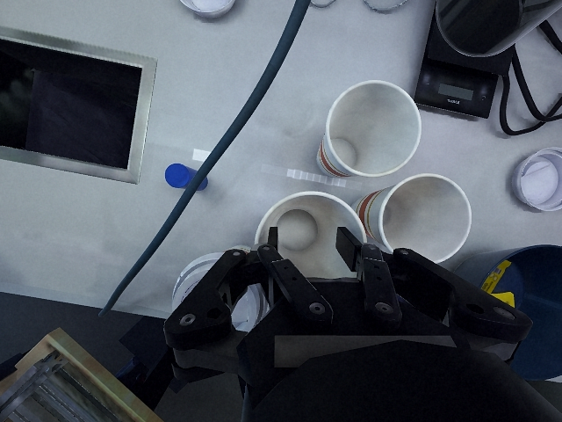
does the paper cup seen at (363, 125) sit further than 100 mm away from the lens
yes
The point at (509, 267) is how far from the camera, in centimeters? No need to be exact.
Close to 30 cm.
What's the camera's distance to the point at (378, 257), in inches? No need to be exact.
Its depth is about 4 in.
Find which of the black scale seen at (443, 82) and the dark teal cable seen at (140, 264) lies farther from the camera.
The black scale is further.
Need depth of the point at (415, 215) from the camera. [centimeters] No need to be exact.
I'd estimate 24 cm.
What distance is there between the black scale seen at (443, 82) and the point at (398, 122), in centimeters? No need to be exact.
Approximately 17 cm.
